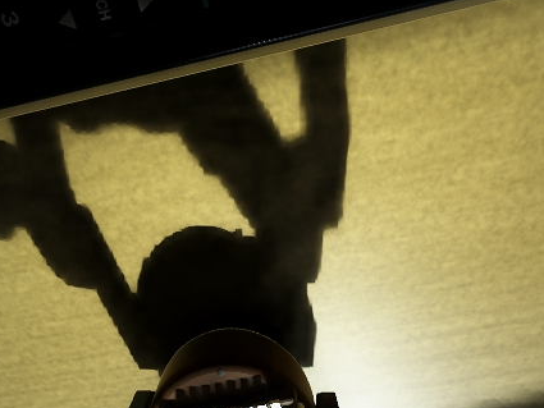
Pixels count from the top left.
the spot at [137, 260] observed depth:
9.6 cm
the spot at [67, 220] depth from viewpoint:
9.1 cm
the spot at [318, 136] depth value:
8.7 cm
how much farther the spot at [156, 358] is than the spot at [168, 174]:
2.2 cm
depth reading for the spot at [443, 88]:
8.4 cm
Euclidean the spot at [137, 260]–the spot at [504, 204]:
12.0 cm
